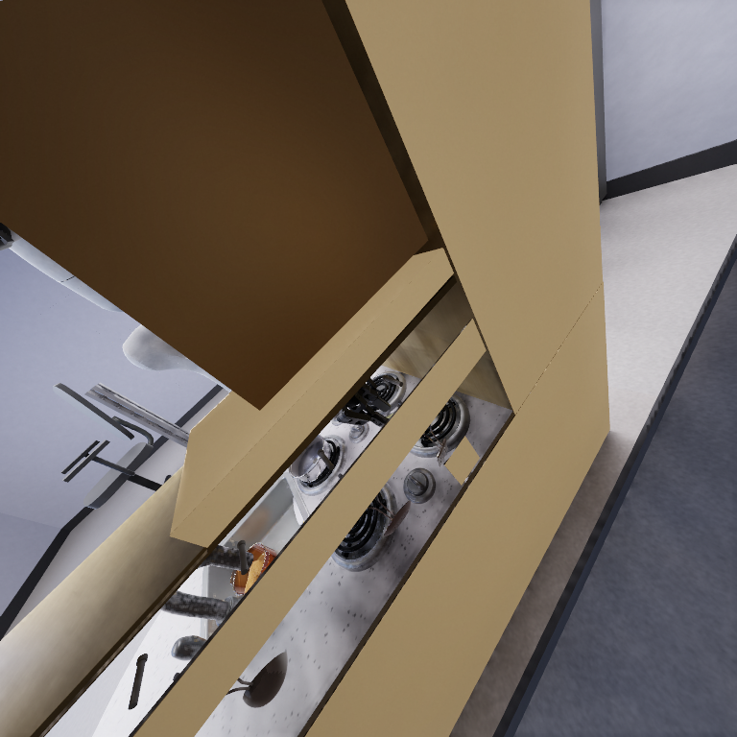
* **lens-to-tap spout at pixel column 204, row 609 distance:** 31 cm.
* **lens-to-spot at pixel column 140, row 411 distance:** 62 cm.
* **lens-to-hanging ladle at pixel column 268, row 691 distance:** 24 cm.
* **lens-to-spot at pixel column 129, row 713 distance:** 39 cm.
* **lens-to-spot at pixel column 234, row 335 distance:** 16 cm.
